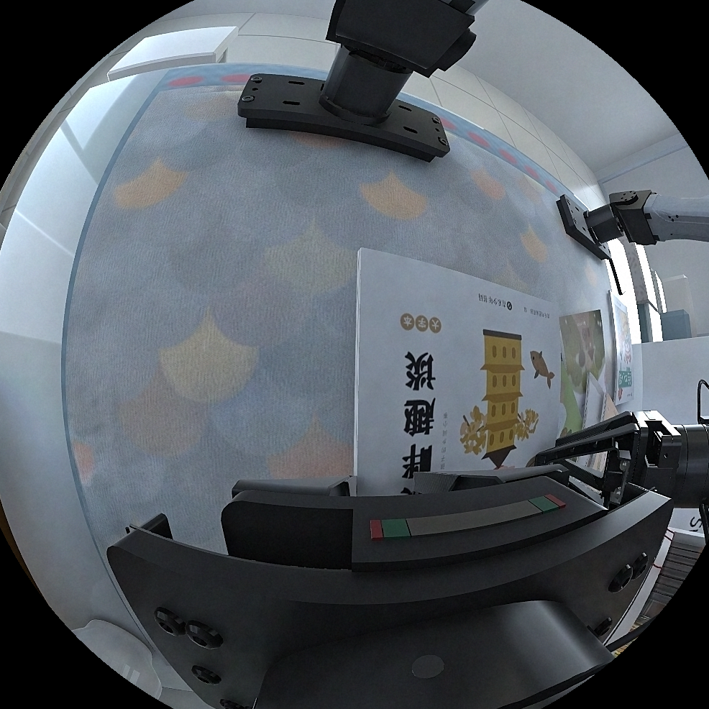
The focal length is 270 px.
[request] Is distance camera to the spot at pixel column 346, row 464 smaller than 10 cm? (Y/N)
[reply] N.
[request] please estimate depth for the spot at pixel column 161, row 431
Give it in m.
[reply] Around 0.136 m.
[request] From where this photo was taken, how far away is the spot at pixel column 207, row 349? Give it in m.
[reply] Around 0.150 m.
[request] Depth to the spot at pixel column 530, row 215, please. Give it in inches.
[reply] Around 10.9 in.
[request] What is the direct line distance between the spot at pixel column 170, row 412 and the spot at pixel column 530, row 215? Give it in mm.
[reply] Around 436 mm.
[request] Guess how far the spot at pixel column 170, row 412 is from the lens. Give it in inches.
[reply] Around 5.5 in.
